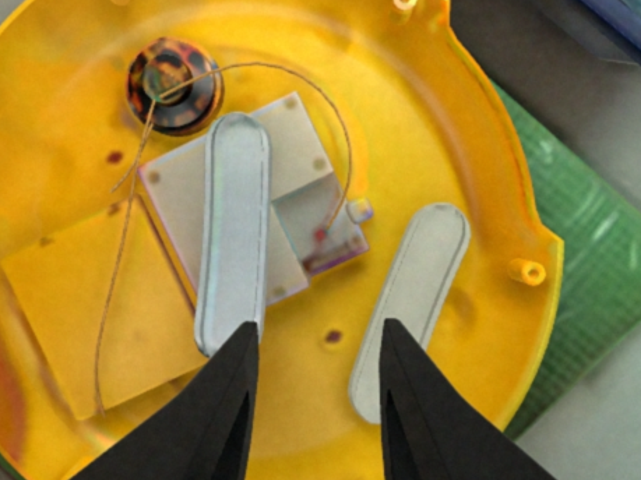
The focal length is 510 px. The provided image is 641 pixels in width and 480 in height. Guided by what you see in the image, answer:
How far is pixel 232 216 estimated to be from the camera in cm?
15.6

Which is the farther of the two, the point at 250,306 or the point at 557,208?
the point at 557,208

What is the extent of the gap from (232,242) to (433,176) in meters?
0.071

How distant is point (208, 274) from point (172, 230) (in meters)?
0.018

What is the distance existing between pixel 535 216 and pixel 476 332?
0.043 meters

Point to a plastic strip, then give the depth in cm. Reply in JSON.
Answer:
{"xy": [229, 240], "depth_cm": 15.6}

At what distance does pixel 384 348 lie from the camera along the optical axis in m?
0.108

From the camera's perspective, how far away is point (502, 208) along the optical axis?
0.168 meters

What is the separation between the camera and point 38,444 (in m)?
0.165

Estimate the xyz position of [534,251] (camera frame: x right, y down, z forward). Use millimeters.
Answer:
(66, 4, 160)

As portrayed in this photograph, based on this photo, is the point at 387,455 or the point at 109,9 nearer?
the point at 387,455

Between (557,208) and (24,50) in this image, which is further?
(557,208)

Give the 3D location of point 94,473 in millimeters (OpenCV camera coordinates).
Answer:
(-27, 28, 61)

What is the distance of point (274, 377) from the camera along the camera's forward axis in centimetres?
17.7

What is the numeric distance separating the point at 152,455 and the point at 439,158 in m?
0.135

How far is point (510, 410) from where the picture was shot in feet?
0.504

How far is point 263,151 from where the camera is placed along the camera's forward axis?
0.152m

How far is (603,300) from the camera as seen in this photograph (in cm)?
18.2
